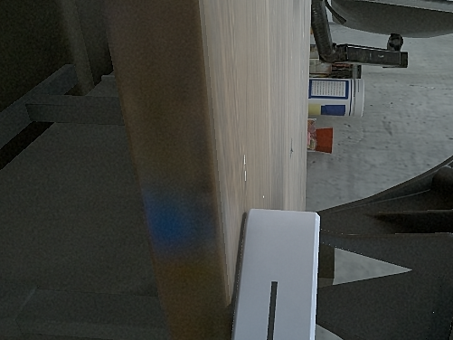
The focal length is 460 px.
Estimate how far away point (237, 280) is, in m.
0.162
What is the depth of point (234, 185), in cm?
14.8
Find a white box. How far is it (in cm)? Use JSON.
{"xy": [278, 293], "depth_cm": 15.2}
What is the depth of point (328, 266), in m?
0.375
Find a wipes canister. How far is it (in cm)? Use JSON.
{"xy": [348, 99], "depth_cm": 122.1}
